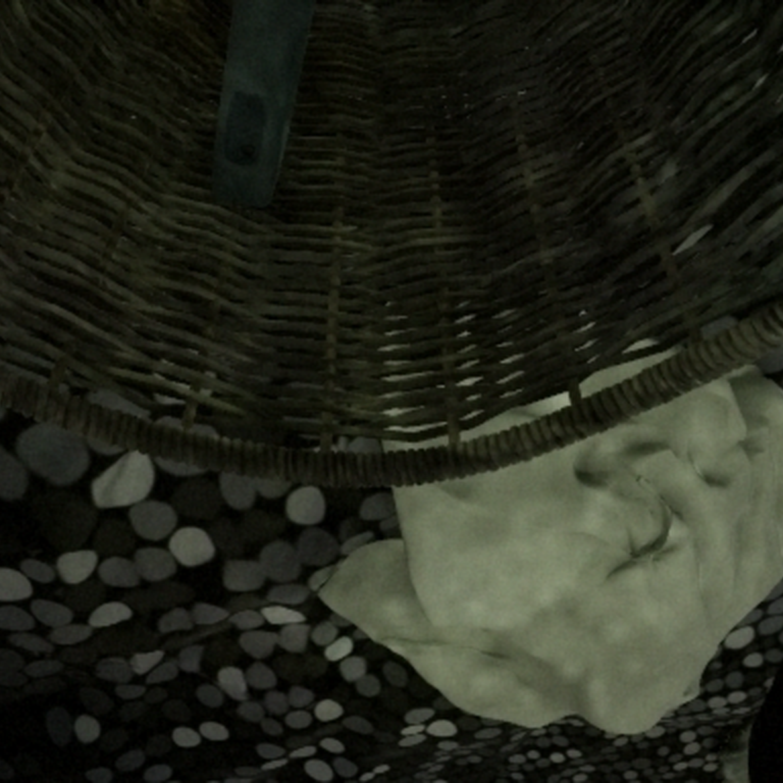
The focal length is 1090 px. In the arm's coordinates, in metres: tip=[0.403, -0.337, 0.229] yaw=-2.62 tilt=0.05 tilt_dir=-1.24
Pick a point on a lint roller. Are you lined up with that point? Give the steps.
Lint roller: at (251, 60)
Where the gripper would land: above the image
Gap right in the image ≈ -0.022 m
Gap up in the image ≈ -0.044 m
Image right, in the arm's axes = (cos(yaw), sin(yaw)) = (cos(-2.62), sin(-2.62)) = (-0.867, -0.498)
Image up, in the arm's axes = (-sin(yaw), cos(yaw)) = (0.498, -0.867)
Move = gap right * image right + gap up * image up = -0.022 * (-0.867, -0.498) + (-0.044) * (0.498, -0.867) = (-0.003, 0.049) m
New position = tip + move = (0.403, -0.337) + (-0.003, 0.049) = (0.400, -0.288) m
Distance to move = sqrt((-0.003)^2 + 0.049^2) = 0.049 m
Lined up (within 0.02 m)? 0.049 >= 0.02, so no
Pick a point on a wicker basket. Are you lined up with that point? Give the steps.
Wicker basket: at (427, 266)
Where the gripper would land: above the image
Gap right in the image ≈ 0.029 m
Gap up in the image ≈ -0.090 m
Image right, in the arm's axes = (cos(yaw), sin(yaw)) = (cos(-2.62), sin(-2.62)) = (-0.867, -0.498)
Image up, in the arm's axes = (-sin(yaw), cos(yaw)) = (0.498, -0.867)
Move = gap right * image right + gap up * image up = 0.029 * (-0.867, -0.498) + (-0.090) * (0.498, -0.867) = (-0.070, 0.064) m
New position = tip + move = (0.403, -0.337) + (-0.070, 0.064) = (0.333, -0.273) m
Distance to move = sqrt((-0.070)^2 + 0.064^2) = 0.095 m
Lined up (within 0.02 m)? 0.095 >= 0.02, so no
